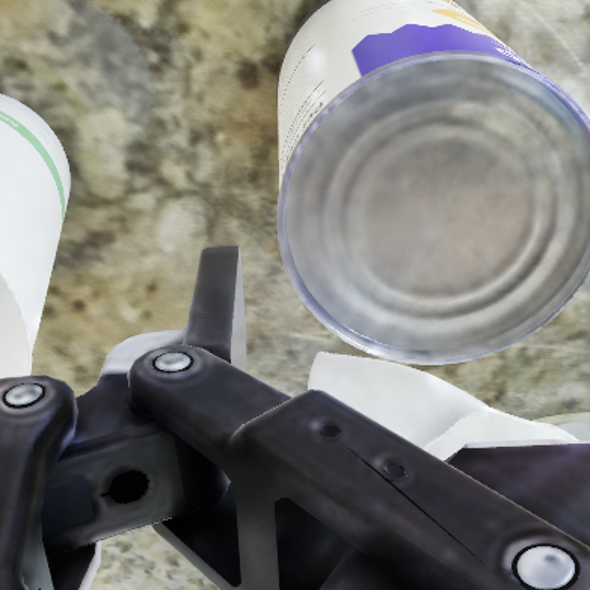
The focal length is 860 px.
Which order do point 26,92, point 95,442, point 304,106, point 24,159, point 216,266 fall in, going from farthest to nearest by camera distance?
point 26,92
point 24,159
point 304,106
point 216,266
point 95,442

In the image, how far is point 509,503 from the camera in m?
0.08

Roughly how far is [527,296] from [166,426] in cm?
11.8

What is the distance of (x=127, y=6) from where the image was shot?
0.27 meters

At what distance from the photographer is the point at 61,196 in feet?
0.89

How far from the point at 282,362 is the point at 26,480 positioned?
0.805 ft

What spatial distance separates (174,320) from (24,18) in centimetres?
11.8

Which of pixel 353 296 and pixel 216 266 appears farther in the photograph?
pixel 353 296

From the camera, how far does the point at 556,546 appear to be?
2.99 inches

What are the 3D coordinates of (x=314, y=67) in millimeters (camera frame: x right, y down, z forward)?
(5, -58, 216)

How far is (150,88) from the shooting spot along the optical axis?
0.29m

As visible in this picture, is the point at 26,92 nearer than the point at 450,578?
No

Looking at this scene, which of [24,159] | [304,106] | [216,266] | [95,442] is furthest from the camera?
[24,159]

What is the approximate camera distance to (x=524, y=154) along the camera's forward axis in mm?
186

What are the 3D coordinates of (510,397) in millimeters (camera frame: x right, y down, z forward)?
(88, 42, 347)

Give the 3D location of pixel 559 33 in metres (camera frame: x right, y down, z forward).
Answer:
(0.088, -0.087, 0.280)

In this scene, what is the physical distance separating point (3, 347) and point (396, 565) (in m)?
0.20

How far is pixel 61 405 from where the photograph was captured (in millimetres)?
106

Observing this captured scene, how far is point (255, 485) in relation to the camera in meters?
0.10

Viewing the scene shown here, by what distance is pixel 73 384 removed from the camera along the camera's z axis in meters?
0.34

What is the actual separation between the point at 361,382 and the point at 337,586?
0.20 meters

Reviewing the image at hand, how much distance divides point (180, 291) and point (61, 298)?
0.04m

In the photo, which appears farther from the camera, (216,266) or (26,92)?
(26,92)
